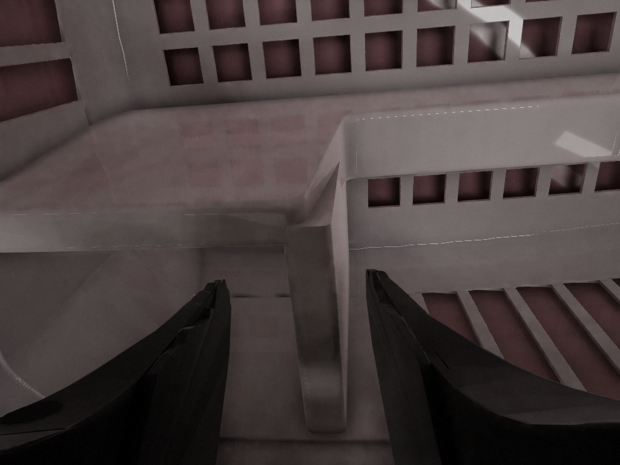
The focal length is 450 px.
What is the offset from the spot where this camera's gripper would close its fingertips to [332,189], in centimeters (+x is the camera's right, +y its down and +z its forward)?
(1.0, -2.1, -0.5)

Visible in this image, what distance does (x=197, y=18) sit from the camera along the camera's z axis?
173mm

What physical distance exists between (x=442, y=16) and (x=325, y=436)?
0.15 metres

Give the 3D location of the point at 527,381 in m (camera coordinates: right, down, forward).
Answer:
(0.031, 0.021, 0.066)

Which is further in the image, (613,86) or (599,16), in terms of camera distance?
(599,16)

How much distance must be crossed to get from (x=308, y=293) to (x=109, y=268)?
0.328 ft

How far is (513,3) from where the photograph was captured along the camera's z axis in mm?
168

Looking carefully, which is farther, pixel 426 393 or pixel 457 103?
pixel 457 103

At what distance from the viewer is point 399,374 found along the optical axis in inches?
3.81

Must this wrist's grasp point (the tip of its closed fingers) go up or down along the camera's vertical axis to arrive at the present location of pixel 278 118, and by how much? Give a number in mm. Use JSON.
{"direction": "up", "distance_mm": 49}

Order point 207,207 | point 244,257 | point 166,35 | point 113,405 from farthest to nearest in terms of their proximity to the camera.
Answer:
point 244,257
point 166,35
point 207,207
point 113,405

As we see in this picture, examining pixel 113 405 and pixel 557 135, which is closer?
pixel 113 405

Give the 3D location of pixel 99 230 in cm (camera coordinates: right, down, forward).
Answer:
(-5.1, -0.1, 11.0)

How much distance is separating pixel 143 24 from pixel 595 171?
0.645 ft

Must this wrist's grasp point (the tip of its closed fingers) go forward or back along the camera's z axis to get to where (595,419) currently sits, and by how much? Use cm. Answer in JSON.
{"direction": "back", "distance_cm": 9.1}

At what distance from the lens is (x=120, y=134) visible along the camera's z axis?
15.9cm

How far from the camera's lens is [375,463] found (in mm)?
130

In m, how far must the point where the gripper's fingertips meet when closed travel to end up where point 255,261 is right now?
0.09

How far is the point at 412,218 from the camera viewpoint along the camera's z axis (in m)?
0.21

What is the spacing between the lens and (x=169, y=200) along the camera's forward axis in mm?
109

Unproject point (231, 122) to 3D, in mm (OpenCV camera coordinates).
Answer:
(-28, -39, 162)

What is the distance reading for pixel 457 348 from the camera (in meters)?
0.08

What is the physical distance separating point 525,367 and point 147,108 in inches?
6.97

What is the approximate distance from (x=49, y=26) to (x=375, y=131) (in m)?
0.12

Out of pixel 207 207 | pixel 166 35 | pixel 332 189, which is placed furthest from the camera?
pixel 166 35

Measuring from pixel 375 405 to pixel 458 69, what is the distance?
5.09 inches

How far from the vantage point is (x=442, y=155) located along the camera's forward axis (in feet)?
0.54
